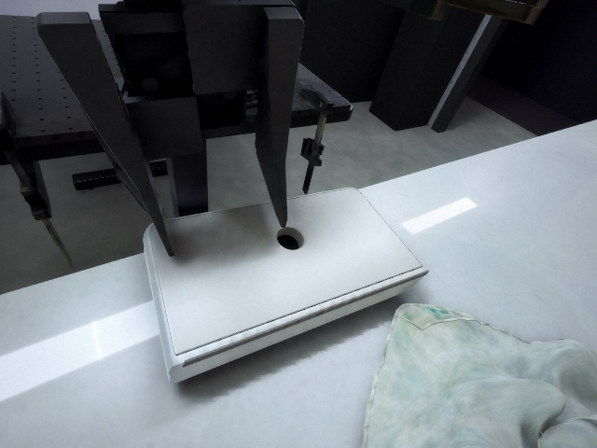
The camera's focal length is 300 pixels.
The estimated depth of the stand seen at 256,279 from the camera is 18.8 centimetres.
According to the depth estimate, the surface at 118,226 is 126.6 centimetres from the camera.
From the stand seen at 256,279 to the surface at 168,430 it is 8.6 centimetres.
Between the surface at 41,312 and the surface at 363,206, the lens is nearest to the surface at 41,312.
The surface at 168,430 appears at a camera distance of 14.8 centimetres.
